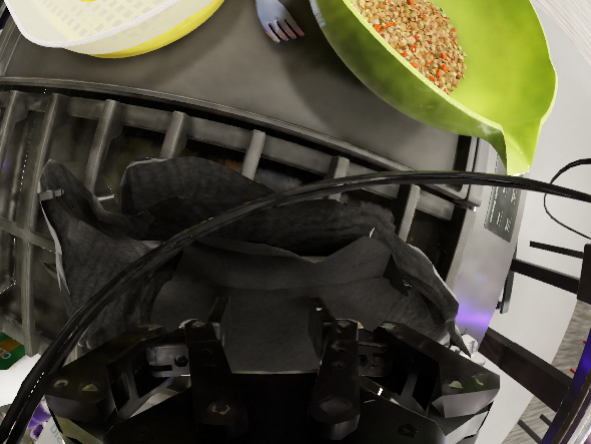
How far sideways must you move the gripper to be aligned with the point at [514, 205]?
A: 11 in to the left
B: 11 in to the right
B: 11 in to the right
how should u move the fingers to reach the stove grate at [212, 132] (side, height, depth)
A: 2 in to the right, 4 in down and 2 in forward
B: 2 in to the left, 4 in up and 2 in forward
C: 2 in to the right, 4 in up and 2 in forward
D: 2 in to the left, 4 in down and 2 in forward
B: 2 in to the left, 4 in up and 2 in forward
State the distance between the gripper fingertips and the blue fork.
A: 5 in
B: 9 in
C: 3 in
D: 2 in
B: 9 in
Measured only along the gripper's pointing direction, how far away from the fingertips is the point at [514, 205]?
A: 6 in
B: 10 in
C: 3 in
C: 3 in
